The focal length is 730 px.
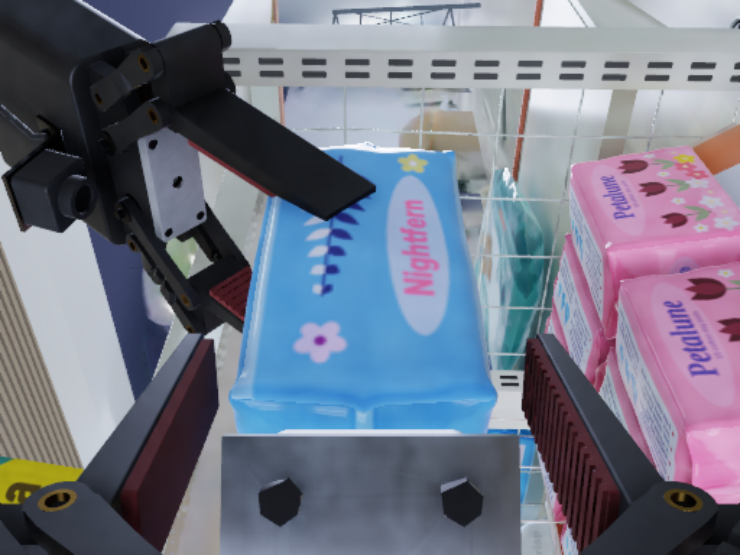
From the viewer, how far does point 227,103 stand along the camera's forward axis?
256mm

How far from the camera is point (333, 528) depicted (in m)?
0.065

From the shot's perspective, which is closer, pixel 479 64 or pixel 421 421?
pixel 421 421

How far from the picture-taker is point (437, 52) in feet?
1.817

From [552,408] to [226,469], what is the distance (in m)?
0.117

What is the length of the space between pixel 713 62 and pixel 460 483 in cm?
58.5

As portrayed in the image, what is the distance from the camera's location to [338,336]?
0.613 ft

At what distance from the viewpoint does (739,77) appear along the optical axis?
563mm

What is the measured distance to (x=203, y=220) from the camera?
0.323 m

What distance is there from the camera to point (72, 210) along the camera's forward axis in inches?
11.18

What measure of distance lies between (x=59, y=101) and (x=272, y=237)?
5.30 inches

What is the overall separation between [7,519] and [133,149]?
191mm

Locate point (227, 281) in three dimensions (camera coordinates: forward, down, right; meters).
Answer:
(0.311, 0.002, -0.061)

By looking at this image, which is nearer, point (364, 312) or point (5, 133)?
point (364, 312)

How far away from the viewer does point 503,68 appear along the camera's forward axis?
560 mm

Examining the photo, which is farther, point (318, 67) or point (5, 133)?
point (318, 67)

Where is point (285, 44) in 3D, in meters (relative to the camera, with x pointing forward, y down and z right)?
(0.562, -0.181, -0.065)

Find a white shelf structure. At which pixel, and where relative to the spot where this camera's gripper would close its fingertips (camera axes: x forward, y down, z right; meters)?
(380, 58), offset (0.344, -0.190, 0.008)
